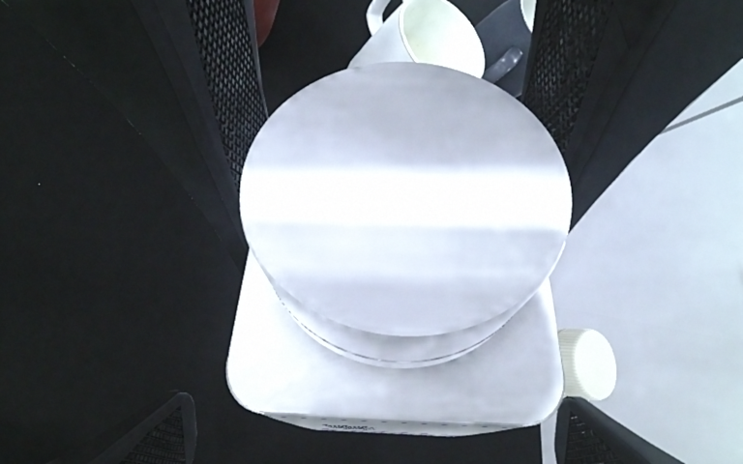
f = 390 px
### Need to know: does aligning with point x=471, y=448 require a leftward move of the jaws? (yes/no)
no

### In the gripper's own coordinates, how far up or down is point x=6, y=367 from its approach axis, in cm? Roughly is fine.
4 centimetres down

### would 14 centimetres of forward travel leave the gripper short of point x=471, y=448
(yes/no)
yes

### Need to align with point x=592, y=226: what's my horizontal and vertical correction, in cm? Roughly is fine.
21 centimetres right / 1 centimetre up

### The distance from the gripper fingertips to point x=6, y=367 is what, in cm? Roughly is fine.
22 centimetres

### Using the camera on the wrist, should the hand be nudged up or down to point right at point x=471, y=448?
down

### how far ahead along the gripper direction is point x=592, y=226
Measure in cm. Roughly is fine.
28 centimetres

